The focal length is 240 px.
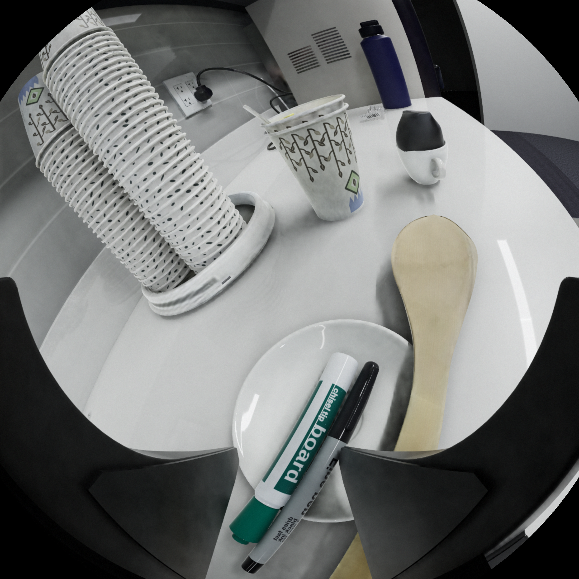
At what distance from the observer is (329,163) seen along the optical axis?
0.637 ft

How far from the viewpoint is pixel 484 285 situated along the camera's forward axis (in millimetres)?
133

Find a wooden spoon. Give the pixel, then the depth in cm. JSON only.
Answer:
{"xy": [426, 282], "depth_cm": 13.0}

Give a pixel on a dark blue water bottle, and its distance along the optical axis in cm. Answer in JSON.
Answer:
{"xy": [377, 44], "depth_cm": 35.2}

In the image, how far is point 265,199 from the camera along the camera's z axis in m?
0.368

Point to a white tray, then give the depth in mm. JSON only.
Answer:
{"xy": [247, 241], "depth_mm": 254}

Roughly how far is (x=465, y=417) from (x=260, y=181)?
47.5 centimetres

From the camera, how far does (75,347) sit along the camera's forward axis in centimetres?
24.0

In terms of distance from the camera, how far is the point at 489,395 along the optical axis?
0.304 ft

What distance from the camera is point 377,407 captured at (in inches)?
4.54

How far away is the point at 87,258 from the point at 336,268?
365 mm

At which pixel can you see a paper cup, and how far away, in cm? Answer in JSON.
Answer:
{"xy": [323, 143], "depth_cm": 17.8}

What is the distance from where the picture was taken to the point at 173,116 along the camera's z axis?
1.259 feet

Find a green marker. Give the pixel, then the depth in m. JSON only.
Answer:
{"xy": [293, 448], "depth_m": 0.097}

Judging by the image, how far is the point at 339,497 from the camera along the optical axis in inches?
3.40

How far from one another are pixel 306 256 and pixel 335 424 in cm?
16.3

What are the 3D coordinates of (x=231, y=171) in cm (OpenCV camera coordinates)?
(-14.5, -29.7, 53.5)

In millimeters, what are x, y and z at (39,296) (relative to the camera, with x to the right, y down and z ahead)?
(-357, 9, 204)

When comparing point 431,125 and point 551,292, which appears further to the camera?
point 431,125

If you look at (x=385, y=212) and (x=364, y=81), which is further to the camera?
(x=364, y=81)

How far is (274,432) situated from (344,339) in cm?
7.4

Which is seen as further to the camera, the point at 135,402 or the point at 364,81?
the point at 364,81
